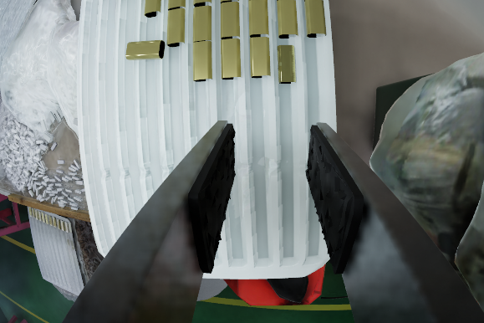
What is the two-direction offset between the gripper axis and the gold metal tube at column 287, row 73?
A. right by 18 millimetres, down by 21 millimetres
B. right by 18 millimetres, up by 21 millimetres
B
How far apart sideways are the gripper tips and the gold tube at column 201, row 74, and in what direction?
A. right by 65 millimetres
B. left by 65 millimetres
B
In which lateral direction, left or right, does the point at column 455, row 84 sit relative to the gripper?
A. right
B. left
A
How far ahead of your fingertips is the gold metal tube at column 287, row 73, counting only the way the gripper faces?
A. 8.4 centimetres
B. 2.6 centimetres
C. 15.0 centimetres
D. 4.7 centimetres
C
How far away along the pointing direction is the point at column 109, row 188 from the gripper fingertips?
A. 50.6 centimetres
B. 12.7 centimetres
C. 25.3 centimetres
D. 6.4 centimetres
B
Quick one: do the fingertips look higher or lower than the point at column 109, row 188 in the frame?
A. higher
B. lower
A
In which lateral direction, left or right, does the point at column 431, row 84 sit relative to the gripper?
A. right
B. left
A
